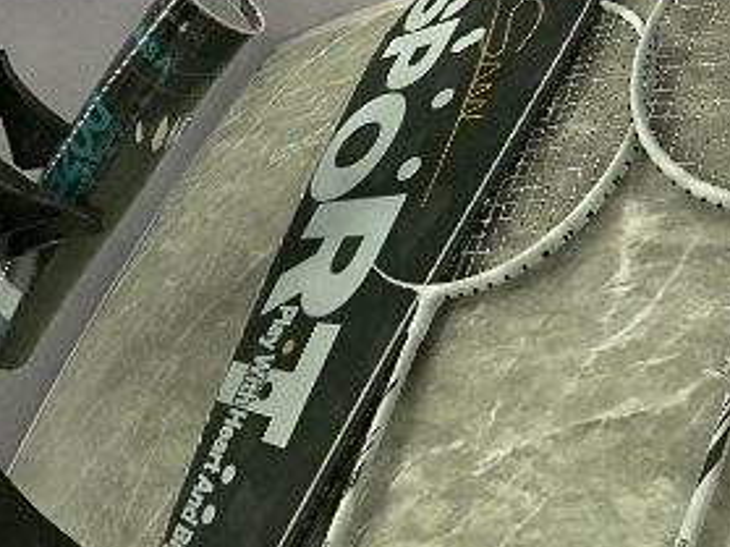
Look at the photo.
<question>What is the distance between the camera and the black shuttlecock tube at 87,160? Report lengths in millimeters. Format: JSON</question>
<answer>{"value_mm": 433}</answer>
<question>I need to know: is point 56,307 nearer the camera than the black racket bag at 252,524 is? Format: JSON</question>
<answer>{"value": false}</answer>
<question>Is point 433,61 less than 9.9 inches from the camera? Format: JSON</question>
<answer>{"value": false}</answer>
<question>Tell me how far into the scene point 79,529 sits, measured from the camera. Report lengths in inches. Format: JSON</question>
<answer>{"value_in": 19.9}</answer>
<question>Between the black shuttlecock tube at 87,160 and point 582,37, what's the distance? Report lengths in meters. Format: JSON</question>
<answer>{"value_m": 0.335}</answer>
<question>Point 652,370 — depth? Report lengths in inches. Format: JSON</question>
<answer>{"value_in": 10.4}</answer>
